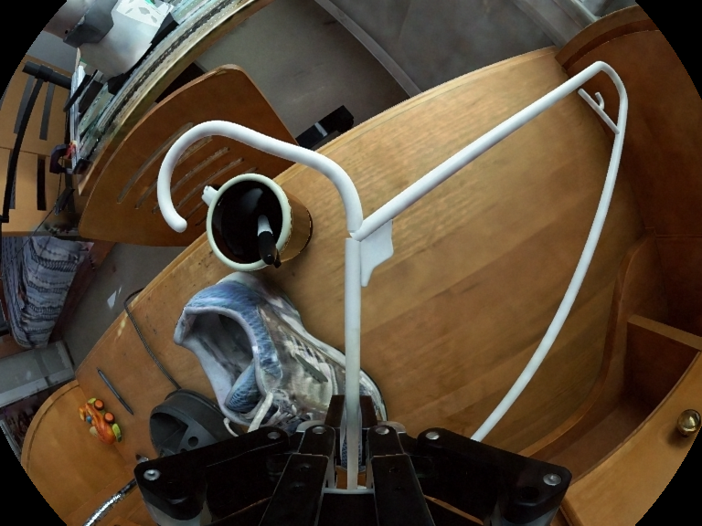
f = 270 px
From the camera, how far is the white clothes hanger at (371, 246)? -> 0.112 m
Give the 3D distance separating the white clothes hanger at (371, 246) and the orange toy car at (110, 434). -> 0.707 m
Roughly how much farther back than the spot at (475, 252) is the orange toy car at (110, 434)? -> 0.085 m
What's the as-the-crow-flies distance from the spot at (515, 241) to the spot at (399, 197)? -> 0.198 m
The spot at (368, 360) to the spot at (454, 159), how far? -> 0.221 m
